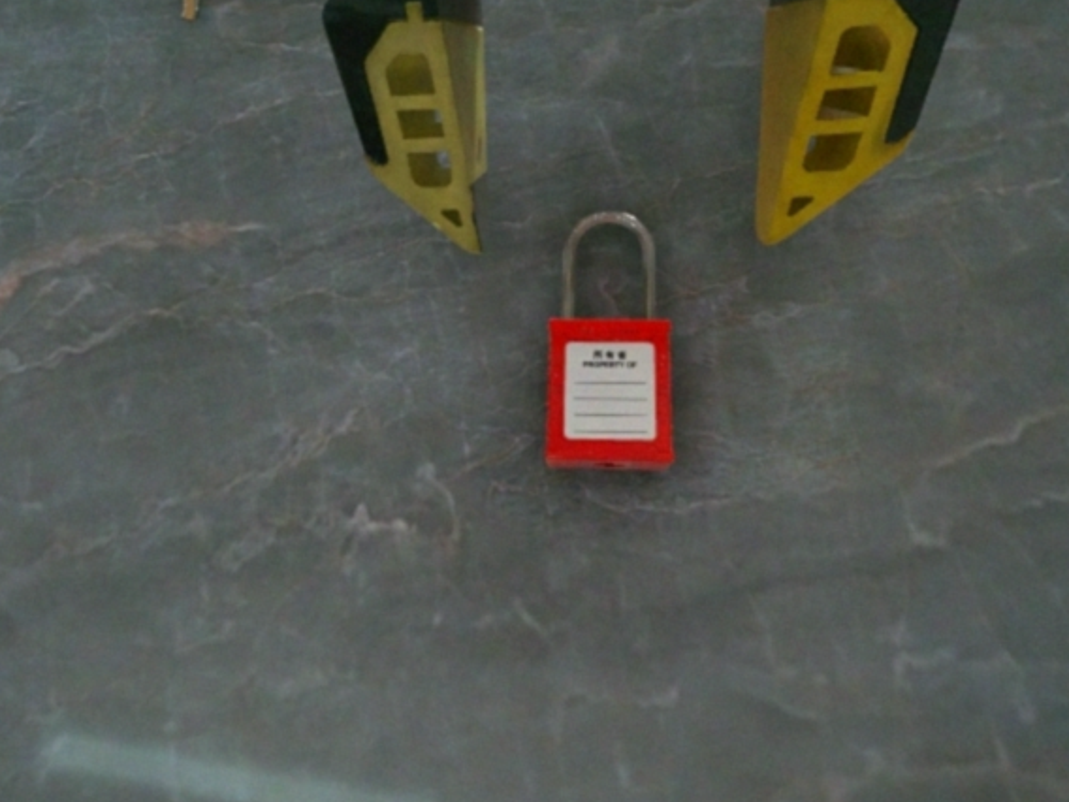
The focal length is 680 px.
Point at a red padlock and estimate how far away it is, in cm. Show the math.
Location: (631, 409)
Edge pixels: (550, 340), (667, 340)
Size in pixels = 667 - 550 = 117 px
True size ≈ 3.6 cm
Distance = focal length * true size / size in pixels = 680 * 3.6 / 117 = 20.9 cm
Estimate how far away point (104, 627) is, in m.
0.217
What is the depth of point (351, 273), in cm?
24.5
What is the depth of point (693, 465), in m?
0.219
